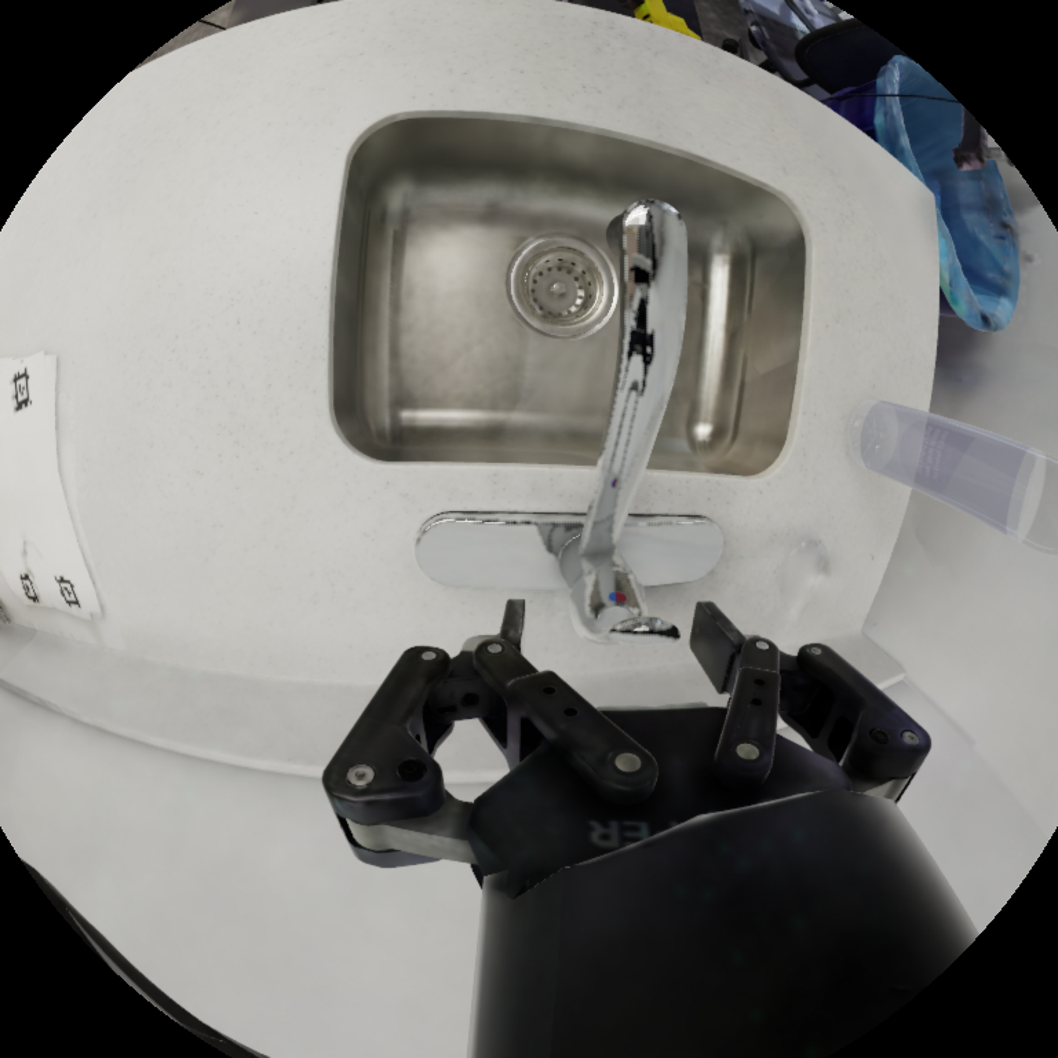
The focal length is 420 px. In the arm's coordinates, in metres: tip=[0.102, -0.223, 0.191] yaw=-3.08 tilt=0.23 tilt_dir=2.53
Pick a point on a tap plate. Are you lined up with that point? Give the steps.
Tap plate: at (511, 554)
Going straight down, the gripper lands at: (543, 497)
Offset right in the image ≈ -0.024 m
Offset up in the image ≈ -0.036 m
Image right, in the arm's axes = (cos(yaw), sin(yaw)) = (cos(-3.08), sin(-3.08)) = (-0.998, -0.062)
Image up, in the arm's axes = (-sin(yaw), cos(yaw)) = (0.062, -0.998)
Move = offset right × image right + offset up × image up = -0.024 × (-0.998, -0.062) + (-0.036) × (0.062, -0.998) = (0.022, 0.037) m
Goal = tip + move = (0.102, -0.223) + (0.022, 0.037) = (0.124, -0.186) m
Length of the move = √(0.022² + 0.037²) = 0.043 m
Lined up (within 0.02 m)? 0.043 ≥ 0.02, so no
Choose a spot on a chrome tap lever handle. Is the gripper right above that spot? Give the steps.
Chrome tap lever handle: at (594, 601)
Going straight down, the gripper lands at: (543, 497)
Offset right in the image ≈ 0.011 m
Offset up in the image ≈ -0.025 m
Image right, in the arm's axes = (cos(yaw), sin(yaw)) = (cos(-3.08), sin(-3.08)) = (-0.998, -0.062)
Image up, in the arm's axes = (-sin(yaw), cos(yaw)) = (0.062, -0.998)
Move = offset right × image right + offset up × image up = 0.011 × (-0.998, -0.062) + (-0.025) × (0.062, -0.998) = (-0.013, 0.024) m
Goal = tip + move = (0.102, -0.223) + (-0.013, 0.024) = (0.089, -0.199) m
Length of the move = √((-0.013)² + 0.024²) = 0.027 m
Lined up (within 0.02 m)? 0.027 ≥ 0.02, so no
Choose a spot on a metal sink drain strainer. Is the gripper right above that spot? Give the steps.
Metal sink drain strainer: at (564, 296)
Going straight down, the gripper lands at: (543, 497)
Offset right in the image ≈ 0.052 m
Offset up in the image ≈ 0.174 m
Image right, in the arm's axes = (cos(yaw), sin(yaw)) = (cos(-3.08), sin(-3.08)) = (-0.998, -0.062)
Image up, in the arm's axes = (-sin(yaw), cos(yaw)) = (0.062, -0.998)
Move = offset right × image right + offset up × image up = 0.052 × (-0.998, -0.062) + 0.174 × (0.062, -0.998) = (-0.041, -0.177) m
Goal = tip + move = (0.102, -0.223) + (-0.041, -0.177) = (0.061, -0.400) m
Length of the move = √((-0.041)² + (-0.177)²) = 0.182 m
Lined up (within 0.02 m)? 0.182 ≥ 0.02, so no
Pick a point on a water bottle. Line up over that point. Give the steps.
Water bottle: at (953, 448)
Going straight down, the gripper lands at: (543, 497)
Offset right in the image ≈ 0.302 m
Offset up in the image ≈ 0.085 m
Image right, in the arm's axes = (cos(yaw), sin(yaw)) = (cos(-3.08), sin(-3.08)) = (-0.998, -0.062)
Image up, in the arm's axes = (-sin(yaw), cos(yaw)) = (0.062, -0.998)
Move = offset right × image right + offset up × image up = 0.302 × (-0.998, -0.062) + 0.085 × (0.062, -0.998) = (-0.296, -0.104) m
Goal = tip + move = (0.102, -0.223) + (-0.296, -0.104) = (-0.194, -0.327) m
Length of the move = √((-0.296)² + (-0.104)²) = 0.314 m
Already lined up (within 0.02 m)? 0.314 ≥ 0.02, so no
